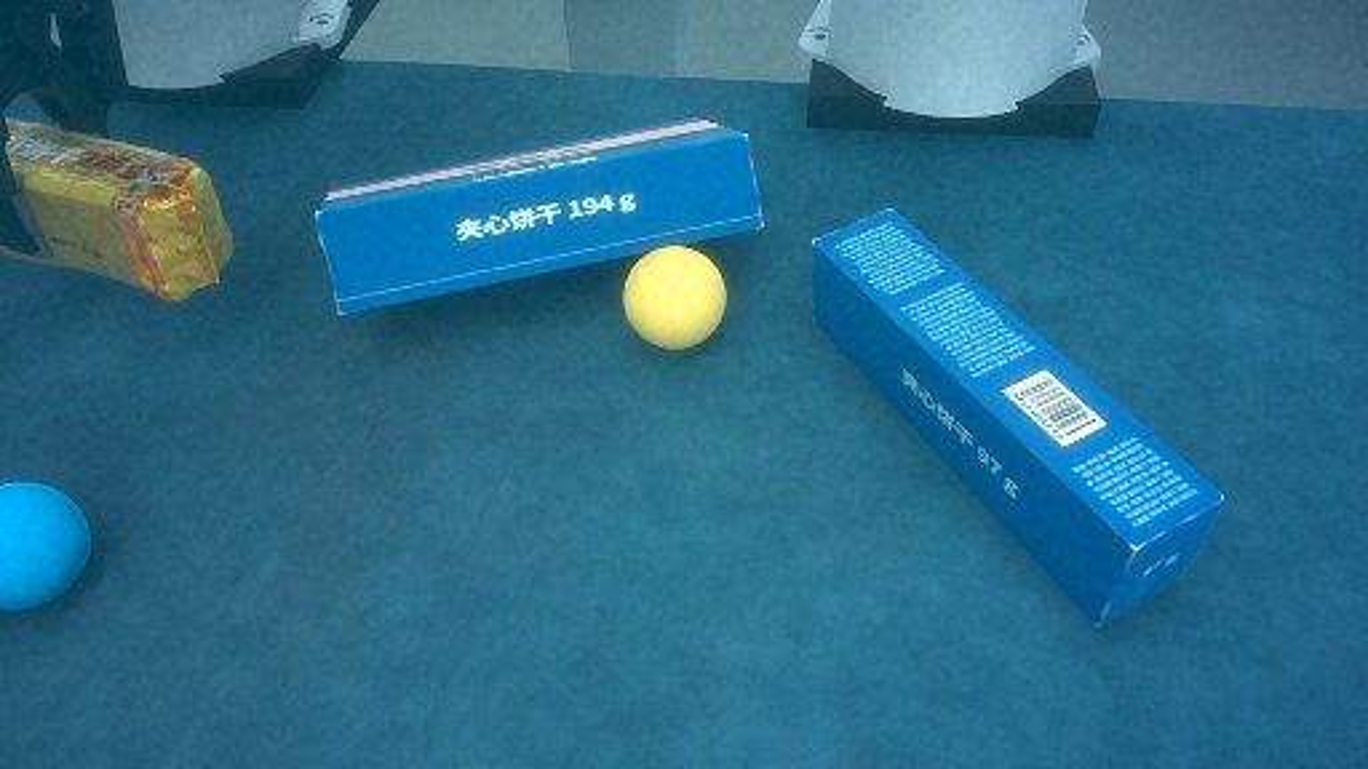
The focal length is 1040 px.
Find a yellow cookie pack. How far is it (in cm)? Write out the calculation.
Location: (142, 244)
Opposite edges: (95, 272), (130, 144)
Size in the image = √((130 - 95)² + (272 - 144)²) = 133 px
Physical size ≈ 6.1 cm
Depth = focal length · physical size / size in the image = 1040 · 6.1 / 133 = 47.7 cm
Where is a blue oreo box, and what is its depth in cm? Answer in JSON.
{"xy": [1110, 479], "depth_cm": 38.0}
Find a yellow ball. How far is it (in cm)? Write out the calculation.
Location: (661, 311)
Opposite edges: (652, 252), (697, 344)
Size in the image = √((697 - 652)² + (344 - 252)²) = 102 px
Physical size ≈ 4.9 cm
Depth = focal length · physical size / size in the image = 1040 · 4.9 / 102 = 50.0 cm
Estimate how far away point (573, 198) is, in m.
0.485
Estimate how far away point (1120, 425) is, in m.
0.398
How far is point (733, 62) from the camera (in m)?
2.133
